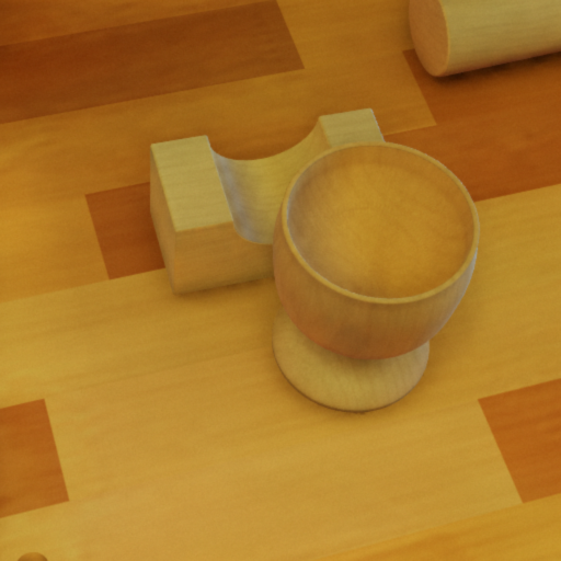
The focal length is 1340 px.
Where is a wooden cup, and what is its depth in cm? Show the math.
Pixel: (365, 245)
Endpoints: (321, 405), (407, 146)
Size in pixels = √((407 − 321)² + (405 − 146)²) = 273 px
True size ≈ 7.0 cm
Depth = focal length × true size ÷ size in pixels = 1340 × 7.0 ÷ 273 = 34.4 cm
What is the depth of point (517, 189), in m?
0.389
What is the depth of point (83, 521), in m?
0.323
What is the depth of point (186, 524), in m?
0.325
